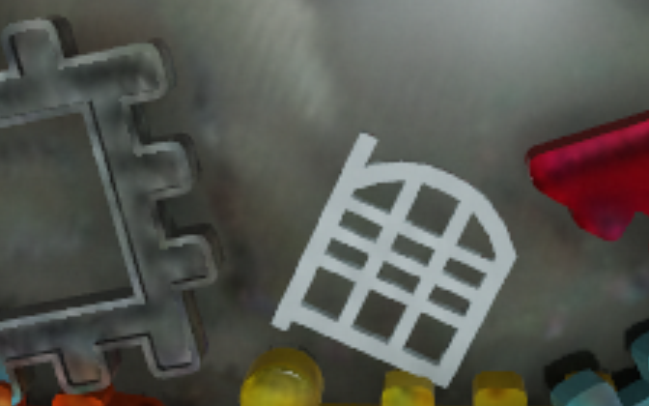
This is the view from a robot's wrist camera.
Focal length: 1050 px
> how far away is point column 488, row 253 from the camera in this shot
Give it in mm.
155
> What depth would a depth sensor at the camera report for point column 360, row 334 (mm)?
157
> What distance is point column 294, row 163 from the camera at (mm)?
154
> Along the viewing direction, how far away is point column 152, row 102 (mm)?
154
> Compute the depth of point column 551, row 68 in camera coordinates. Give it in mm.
147
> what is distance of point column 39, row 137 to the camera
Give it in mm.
157
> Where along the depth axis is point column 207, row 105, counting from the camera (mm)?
153
